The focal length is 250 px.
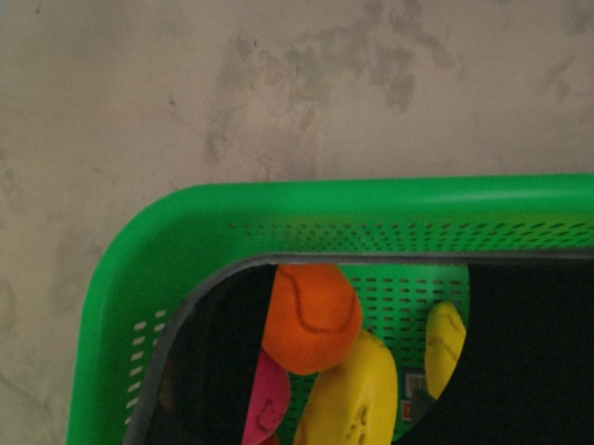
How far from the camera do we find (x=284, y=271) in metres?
0.143

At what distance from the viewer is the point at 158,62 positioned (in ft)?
0.827

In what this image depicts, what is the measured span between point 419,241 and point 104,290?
0.531 feet

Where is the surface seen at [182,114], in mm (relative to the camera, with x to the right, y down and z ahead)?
(-112, -105, 240)

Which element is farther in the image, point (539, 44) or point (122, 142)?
point (122, 142)

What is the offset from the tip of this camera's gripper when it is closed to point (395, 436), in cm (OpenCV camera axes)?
(6.7, 7.7, 7.4)

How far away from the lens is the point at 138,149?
24.2 cm

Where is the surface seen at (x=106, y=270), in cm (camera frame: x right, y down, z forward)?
(-8.8, 2.2, 11.3)

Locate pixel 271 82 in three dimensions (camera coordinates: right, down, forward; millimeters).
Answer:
(-24, -130, 229)

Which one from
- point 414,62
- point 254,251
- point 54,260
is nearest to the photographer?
point 254,251

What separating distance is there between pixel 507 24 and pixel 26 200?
478mm

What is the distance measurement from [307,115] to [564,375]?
0.757 ft

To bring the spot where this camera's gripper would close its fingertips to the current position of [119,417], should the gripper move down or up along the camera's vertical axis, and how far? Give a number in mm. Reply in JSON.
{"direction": "down", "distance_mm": 21}

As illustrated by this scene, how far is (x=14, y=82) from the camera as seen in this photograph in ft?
0.916

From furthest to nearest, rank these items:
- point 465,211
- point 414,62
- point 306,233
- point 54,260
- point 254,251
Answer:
point 54,260, point 414,62, point 254,251, point 306,233, point 465,211

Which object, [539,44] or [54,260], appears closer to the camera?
[539,44]

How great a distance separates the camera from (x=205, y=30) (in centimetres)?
24.8

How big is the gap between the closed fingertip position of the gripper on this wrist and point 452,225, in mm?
99

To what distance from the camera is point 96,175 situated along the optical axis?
0.806 feet

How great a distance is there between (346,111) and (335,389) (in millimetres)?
208

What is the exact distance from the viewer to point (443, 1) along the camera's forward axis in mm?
214

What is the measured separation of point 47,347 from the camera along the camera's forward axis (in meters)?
0.229

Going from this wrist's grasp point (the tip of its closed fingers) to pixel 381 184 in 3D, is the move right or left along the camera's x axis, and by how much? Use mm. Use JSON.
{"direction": "right", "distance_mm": 32}

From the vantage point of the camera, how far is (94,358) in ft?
0.361

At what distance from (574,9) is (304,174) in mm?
251

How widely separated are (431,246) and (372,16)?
0.214 m
